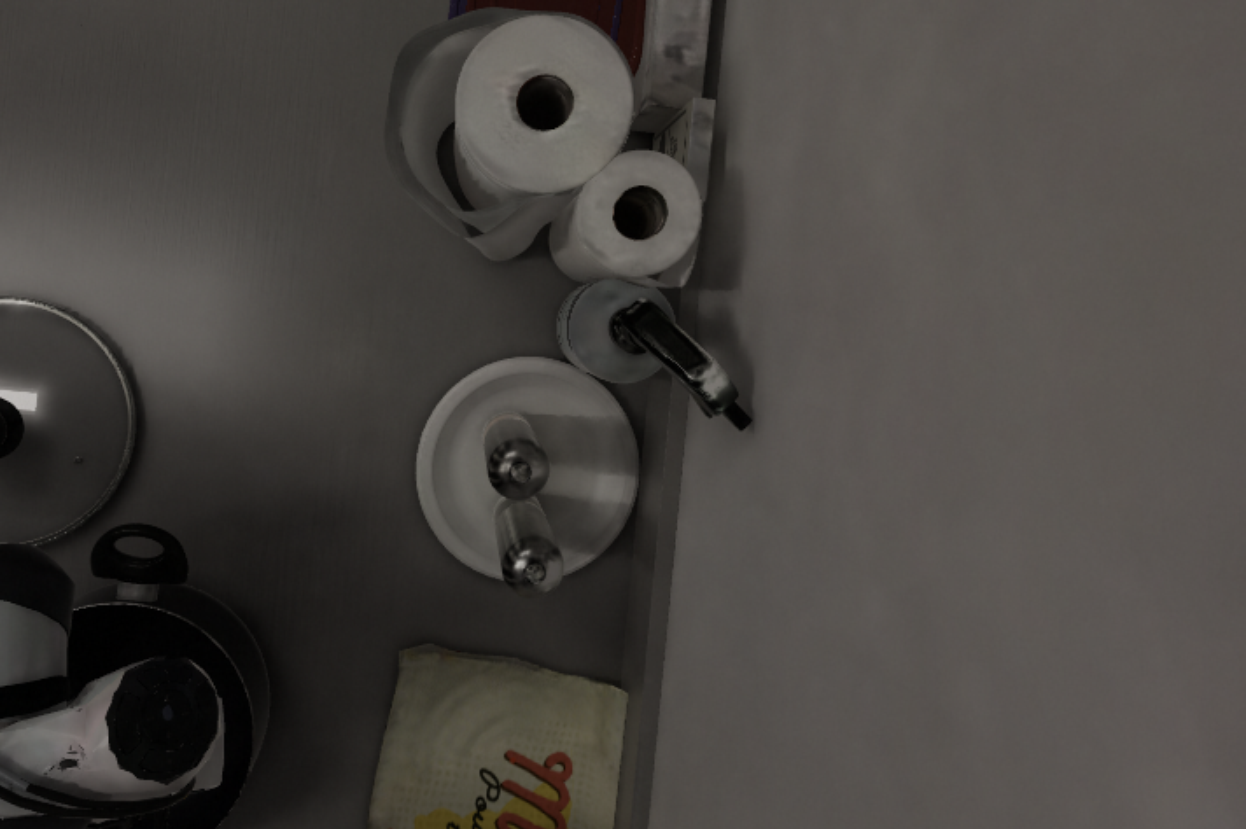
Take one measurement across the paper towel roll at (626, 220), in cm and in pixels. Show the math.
True size ≈ 9.5 cm
Opposite edges: (621, 279), (632, 150)
Apparent size = √((632 − 621)² + (279 − 150)²) = 129 px
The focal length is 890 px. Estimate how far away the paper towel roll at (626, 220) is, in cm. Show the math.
Distance = focal length × true size / apparent size = 890 × 9.5 / 129 = 65.5 cm
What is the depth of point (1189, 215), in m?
0.28
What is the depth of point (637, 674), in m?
0.86
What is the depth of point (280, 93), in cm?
90.2
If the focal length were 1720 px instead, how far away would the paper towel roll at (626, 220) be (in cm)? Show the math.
Distance = focal length × true size / apparent size = 1720 × 9.5 / 129 = 126.7 cm
